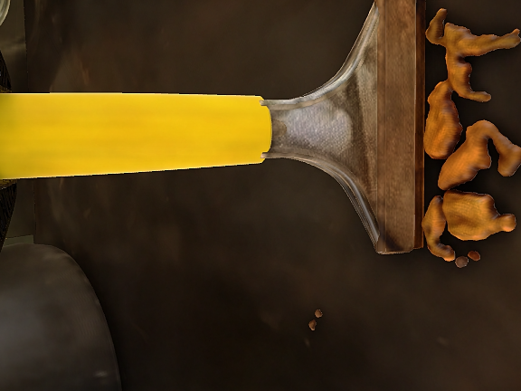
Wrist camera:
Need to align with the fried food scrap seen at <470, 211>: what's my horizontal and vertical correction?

Right by 17cm, down by 3cm

